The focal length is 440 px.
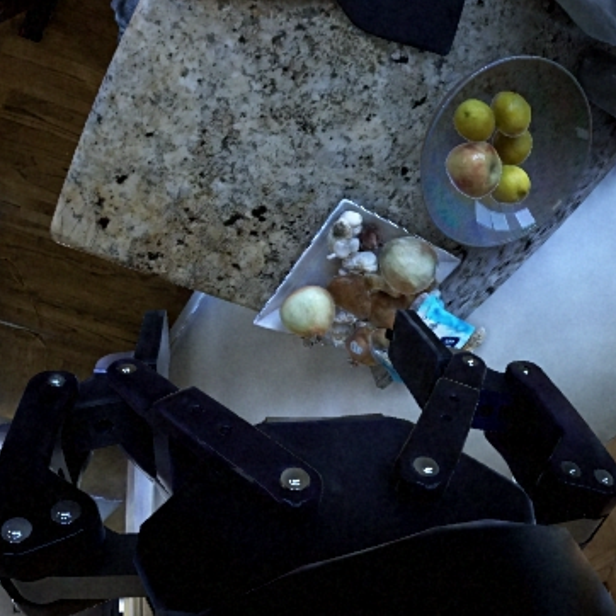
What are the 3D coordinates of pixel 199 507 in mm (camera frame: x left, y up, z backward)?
(19, -37, -73)

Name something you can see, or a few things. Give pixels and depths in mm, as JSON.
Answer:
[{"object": "grey kitchen appliance", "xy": [599, 12], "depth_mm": 362}, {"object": "black spatula", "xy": [422, 22], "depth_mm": 461}, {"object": "yellow lemon", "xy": [519, 109], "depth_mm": 499}, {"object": "dark cup", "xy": [608, 85], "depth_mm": 481}]

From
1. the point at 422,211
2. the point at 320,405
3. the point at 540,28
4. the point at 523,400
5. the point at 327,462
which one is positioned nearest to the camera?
the point at 327,462

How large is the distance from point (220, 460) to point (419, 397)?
0.288 ft

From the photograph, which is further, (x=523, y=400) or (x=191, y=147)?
(x=191, y=147)

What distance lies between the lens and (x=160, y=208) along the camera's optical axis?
0.58 meters

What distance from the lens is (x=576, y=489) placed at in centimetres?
8.2

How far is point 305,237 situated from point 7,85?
47.73 inches

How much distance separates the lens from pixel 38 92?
3.681ft

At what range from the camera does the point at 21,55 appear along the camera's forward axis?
101.3 centimetres

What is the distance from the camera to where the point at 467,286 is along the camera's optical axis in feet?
2.40

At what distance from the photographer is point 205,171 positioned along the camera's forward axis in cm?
55.6

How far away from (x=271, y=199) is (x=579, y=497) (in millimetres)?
578

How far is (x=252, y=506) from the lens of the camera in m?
0.07

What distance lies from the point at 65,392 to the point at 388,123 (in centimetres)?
56.9

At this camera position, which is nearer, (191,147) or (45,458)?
(45,458)

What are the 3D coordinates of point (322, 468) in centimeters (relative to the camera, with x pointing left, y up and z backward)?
(-0.4, -3.3, -8.6)

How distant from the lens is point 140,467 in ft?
0.35
